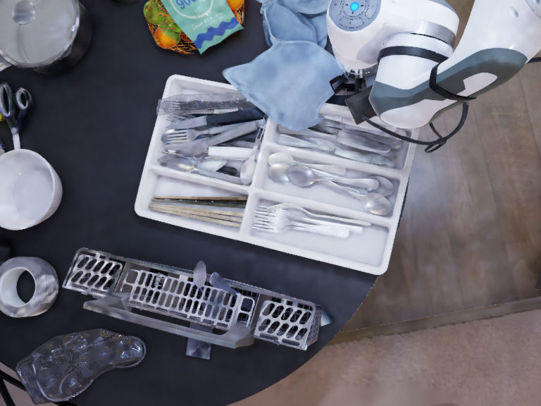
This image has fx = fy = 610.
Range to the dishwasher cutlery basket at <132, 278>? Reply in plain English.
In camera coordinates, the dishwasher cutlery basket at <132, 278> has a depth of 1143 millimeters.

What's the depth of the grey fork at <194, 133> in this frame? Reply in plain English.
From where the picture was taken, the grey fork at <194, 133> is about 1210 millimeters away.

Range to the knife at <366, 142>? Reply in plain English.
The distance from the camera to the knife at <366, 142> is 1152 millimeters.

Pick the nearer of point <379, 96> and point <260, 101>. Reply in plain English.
Comparing point <379, 96> with point <260, 101>, the nearer to the camera is point <379, 96>.

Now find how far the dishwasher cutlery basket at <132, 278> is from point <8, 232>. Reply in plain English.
distance from point <8, 232> to the dishwasher cutlery basket at <132, 278> is roughly 350 millimeters

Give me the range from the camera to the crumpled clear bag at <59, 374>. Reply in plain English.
Looking through the camera, the crumpled clear bag at <59, 374> is about 1209 millimeters away.

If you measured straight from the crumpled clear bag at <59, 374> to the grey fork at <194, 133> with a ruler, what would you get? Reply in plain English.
The grey fork at <194, 133> lies at a distance from the crumpled clear bag at <59, 374> of about 546 millimeters.

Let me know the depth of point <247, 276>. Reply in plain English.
From the viewpoint of this photo, point <247, 276> is 1187 millimeters away.

